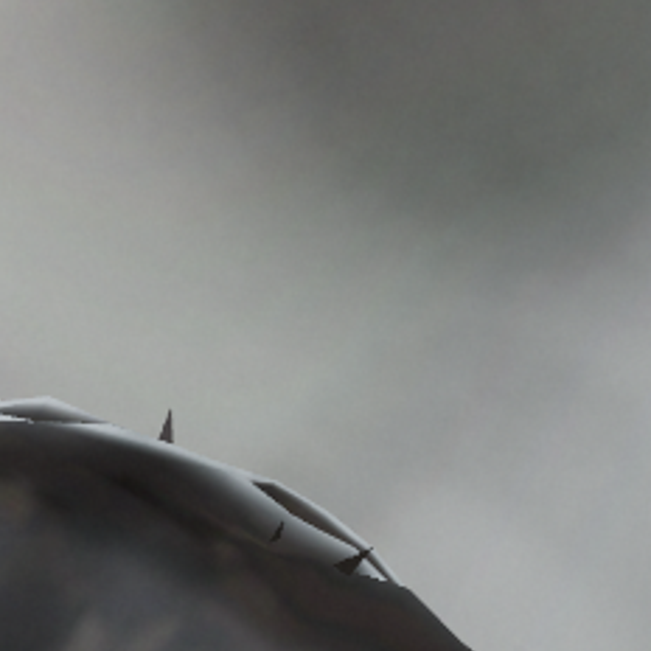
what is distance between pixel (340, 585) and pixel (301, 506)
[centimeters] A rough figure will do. 5 centimeters.
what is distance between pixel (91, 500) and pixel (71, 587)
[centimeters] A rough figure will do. 1 centimeter.
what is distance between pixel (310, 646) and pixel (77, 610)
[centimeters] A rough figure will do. 3 centimeters.
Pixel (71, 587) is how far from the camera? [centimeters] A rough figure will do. 21 centimeters.
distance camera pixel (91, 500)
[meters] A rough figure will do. 0.21 meters.
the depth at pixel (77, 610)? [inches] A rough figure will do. 8 inches.
